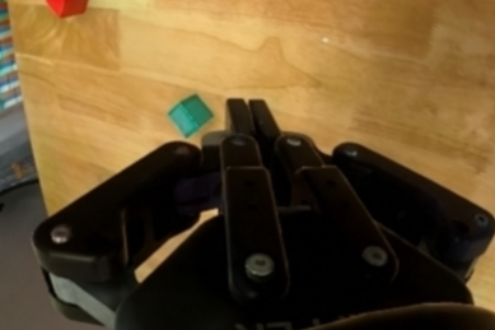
The green block at (188, 121) — how far ahead of the fingertips along the approach axis?
approximately 20.6 cm

L/R offset to the green block at (188, 121) from the tips?
1.8 cm to the left

